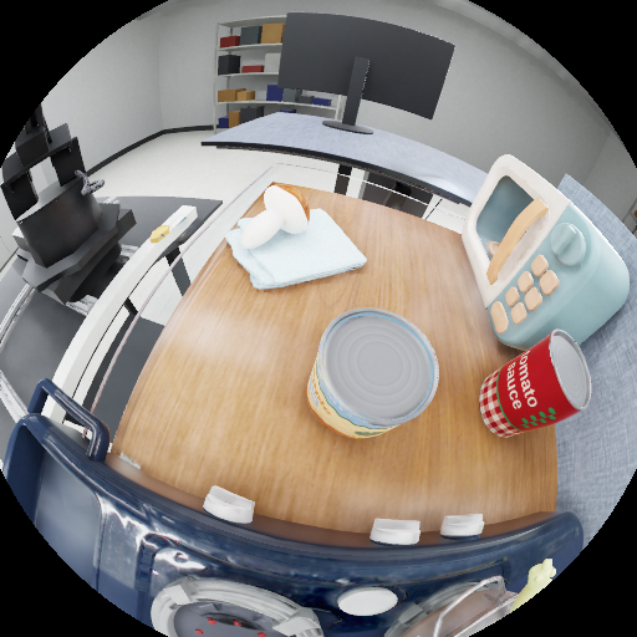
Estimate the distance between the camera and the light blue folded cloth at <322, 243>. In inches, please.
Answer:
9.5 in
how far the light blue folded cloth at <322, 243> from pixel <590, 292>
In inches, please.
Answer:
10.4 in
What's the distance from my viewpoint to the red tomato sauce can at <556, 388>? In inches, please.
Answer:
3.8 in
